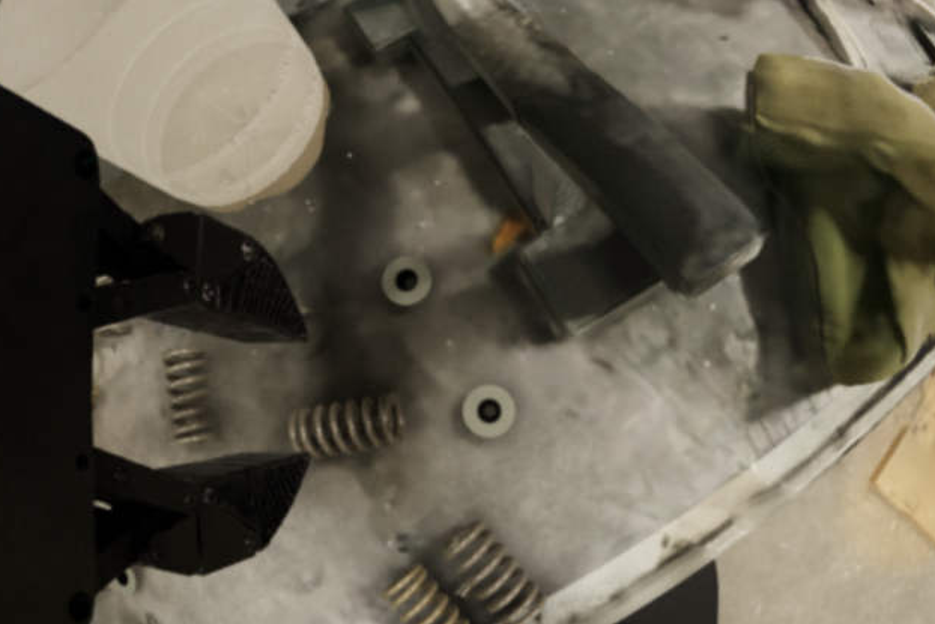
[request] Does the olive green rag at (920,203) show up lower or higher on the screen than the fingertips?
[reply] Higher
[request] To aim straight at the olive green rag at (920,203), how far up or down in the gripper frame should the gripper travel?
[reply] Up by 9.0 cm
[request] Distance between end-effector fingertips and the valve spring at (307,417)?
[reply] 7.6 cm
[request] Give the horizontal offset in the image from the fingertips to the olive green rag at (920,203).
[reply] Right by 28.9 cm
